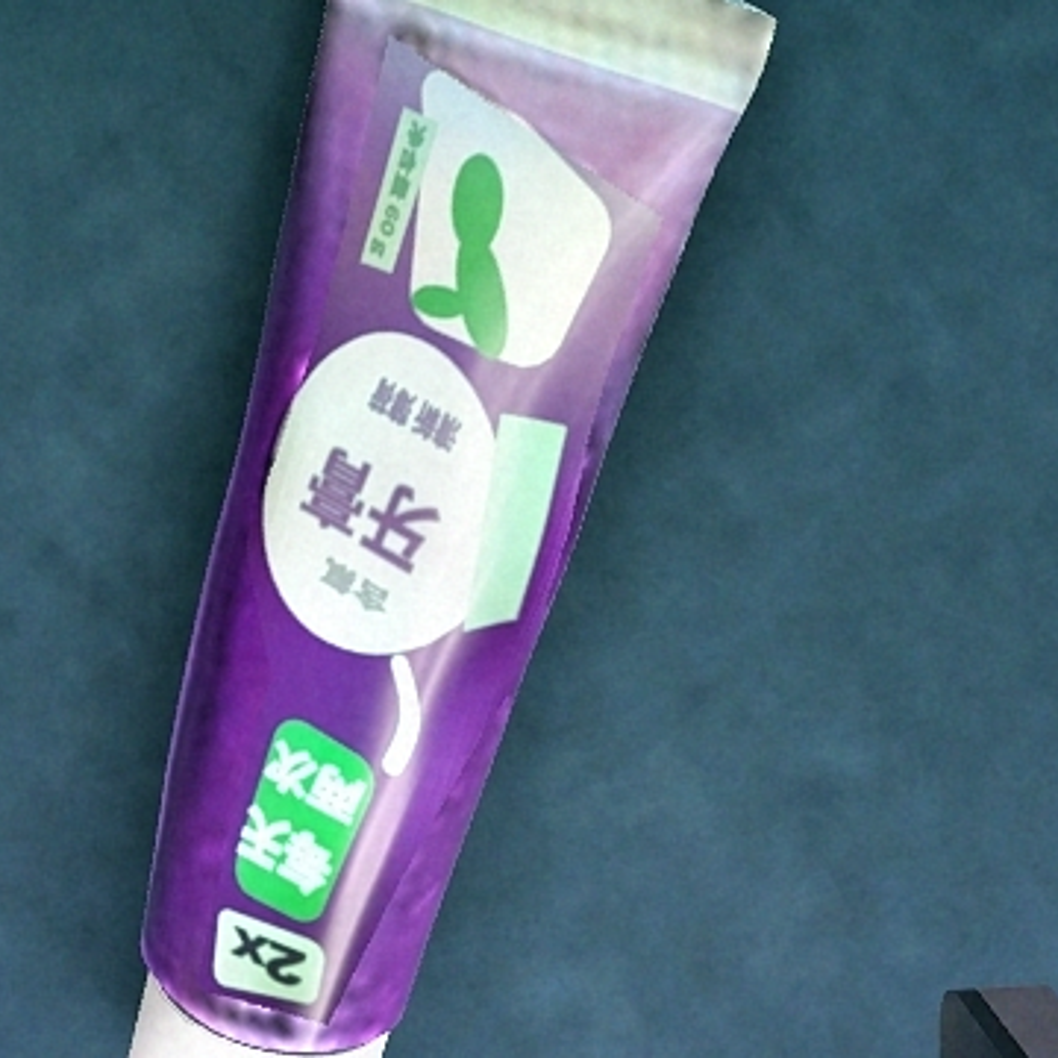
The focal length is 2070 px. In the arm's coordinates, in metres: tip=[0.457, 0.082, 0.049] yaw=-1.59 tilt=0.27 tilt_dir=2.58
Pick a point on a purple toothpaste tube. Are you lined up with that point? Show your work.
Purple toothpaste tube: pixel (565, 201)
Where the gripper would land: (549, 558)
Error right in the image ~ 0.002 m
Error up in the image ~ 0.042 m
Image right, in the arm's axes = (cos(yaw), sin(yaw)) = (cos(-1.59), sin(-1.59)) = (-0.019, -1.000)
Image up, in the arm's axes = (-sin(yaw), cos(yaw)) = (1.000, -0.019)
Move = error right * image right + error up * image up = 0.002 * (-0.019, -1.000) + 0.042 * (1.000, -0.019) = (0.042, -0.003) m
New position = tip + move = (0.457, 0.082) + (0.042, -0.003) = (0.499, 0.079) m
Distance to move = sqrt(0.042**2 + (-0.003)**2) = 0.042 m
Lined up (within 0.02 m)? 0.042 >= 0.02, so no
